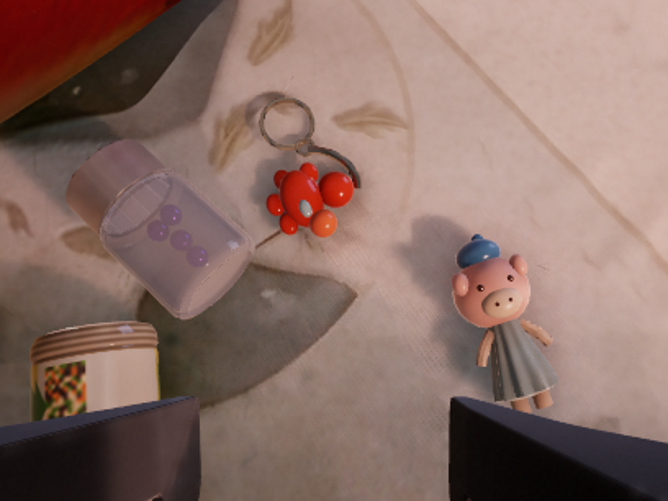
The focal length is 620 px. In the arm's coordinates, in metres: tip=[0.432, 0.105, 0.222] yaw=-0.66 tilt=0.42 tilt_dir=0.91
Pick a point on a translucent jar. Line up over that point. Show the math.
Translucent jar: pixel (151, 234)
Spot straight below the gripper: (358, 399)
Offset right in the image ≈ -0.075 m
Offset up in the image ≈ 0.058 m
Image right, in the arm's axes = (cos(yaw), sin(yaw)) = (cos(-0.66), sin(-0.66)) = (0.790, -0.613)
Image up, in the arm's axes = (-sin(yaw), cos(yaw)) = (0.613, 0.790)
Move = offset right · image right + offset up · image up = -0.075 · (0.790, -0.613) + 0.058 · (0.613, 0.790) = (-0.024, 0.092) m
Target = tip + move = (0.432, 0.105) + (-0.024, 0.092) = (0.408, 0.197) m
Distance to move = √((-0.024)² + 0.092²) = 0.095 m
Lined up to begin with (within 0.02 m)? 0.095 ≥ 0.02, so no
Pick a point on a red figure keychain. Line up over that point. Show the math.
Red figure keychain: pixel (300, 205)
Spot straight below the gripper: (358, 399)
Offset right in the image ≈ -0.025 m
Offset up in the image ≈ 0.076 m
Image right, in the arm's axes = (cos(yaw), sin(yaw)) = (cos(-0.66), sin(-0.66)) = (0.790, -0.613)
Image up, in the arm's axes = (-sin(yaw), cos(yaw)) = (0.613, 0.790)
Move = offset right · image right + offset up · image up = -0.025 · (0.790, -0.613) + 0.076 · (0.613, 0.790) = (0.027, 0.075) m
Target = tip + move = (0.432, 0.105) + (0.027, 0.075) = (0.459, 0.180) m
Distance to move = √(0.027² + 0.075²) = 0.080 m
Lined up to begin with (within 0.02 m)? 0.080 ≥ 0.02, so no
